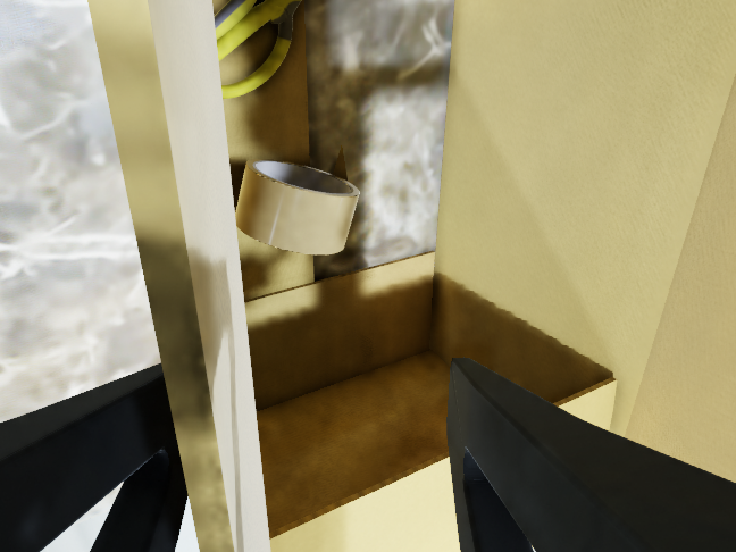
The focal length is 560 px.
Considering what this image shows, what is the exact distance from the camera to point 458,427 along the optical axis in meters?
0.08

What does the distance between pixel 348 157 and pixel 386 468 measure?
0.936 feet

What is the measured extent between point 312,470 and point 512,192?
30.5 cm

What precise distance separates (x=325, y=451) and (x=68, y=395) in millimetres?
230

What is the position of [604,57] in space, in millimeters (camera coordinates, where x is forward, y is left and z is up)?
(374, -158, 146)

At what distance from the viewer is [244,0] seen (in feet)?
1.30

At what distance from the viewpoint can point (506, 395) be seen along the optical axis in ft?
0.21

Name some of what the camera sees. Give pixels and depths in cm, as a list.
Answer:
- tan packing tape roll [272,194]: 40.5 cm

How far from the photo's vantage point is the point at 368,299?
0.59 meters

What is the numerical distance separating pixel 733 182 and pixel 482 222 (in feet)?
0.77

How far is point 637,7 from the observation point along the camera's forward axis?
346 millimetres

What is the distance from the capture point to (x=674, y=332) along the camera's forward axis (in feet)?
1.23

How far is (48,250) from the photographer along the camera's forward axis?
1.383ft

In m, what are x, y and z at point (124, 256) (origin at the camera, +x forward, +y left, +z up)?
(0.451, 0.196, 0.016)

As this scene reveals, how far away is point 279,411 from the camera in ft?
1.90

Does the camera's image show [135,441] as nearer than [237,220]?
Yes

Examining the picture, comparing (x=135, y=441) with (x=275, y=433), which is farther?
(x=275, y=433)
